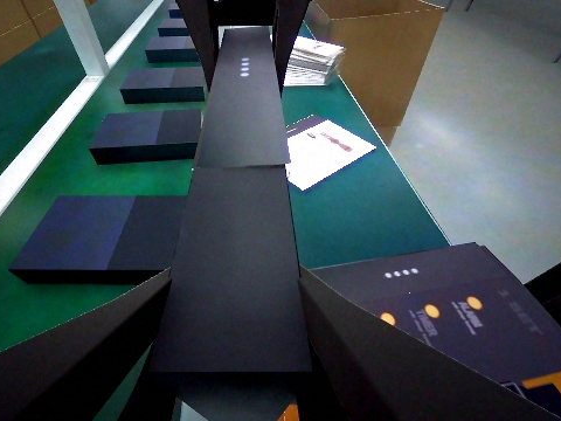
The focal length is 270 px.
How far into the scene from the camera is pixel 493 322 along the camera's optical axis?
20.8cm

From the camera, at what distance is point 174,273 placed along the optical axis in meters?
0.063

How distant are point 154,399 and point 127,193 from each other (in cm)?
37.2

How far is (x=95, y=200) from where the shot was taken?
0.310m

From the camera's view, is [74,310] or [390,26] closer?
[74,310]

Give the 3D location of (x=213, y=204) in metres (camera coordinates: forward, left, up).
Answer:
(0.080, 0.021, 0.002)

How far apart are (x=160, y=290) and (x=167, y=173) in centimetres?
38.7

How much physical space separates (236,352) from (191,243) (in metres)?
0.030

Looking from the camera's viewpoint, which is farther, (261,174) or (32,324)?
(32,324)

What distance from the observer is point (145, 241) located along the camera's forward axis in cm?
27.8

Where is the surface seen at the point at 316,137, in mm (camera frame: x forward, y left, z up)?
(482, -58, 129)

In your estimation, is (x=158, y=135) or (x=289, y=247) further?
(x=158, y=135)

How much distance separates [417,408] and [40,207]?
0.468 meters

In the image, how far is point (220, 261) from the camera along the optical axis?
2.63 inches

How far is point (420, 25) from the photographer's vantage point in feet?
3.039

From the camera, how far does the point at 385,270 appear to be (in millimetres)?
229

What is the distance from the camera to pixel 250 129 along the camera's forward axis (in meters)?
0.107
